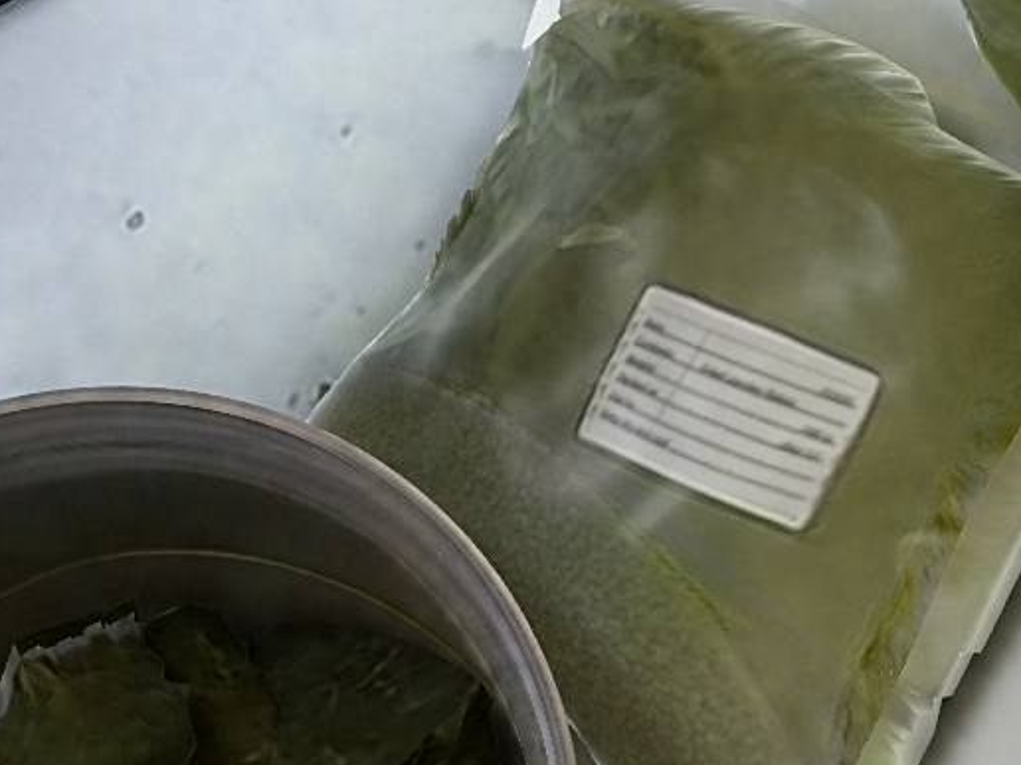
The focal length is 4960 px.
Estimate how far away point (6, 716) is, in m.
1.137
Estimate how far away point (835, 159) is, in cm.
115.1
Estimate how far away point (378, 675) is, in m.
1.173
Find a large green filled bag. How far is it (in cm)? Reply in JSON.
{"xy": [721, 406], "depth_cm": 113.8}
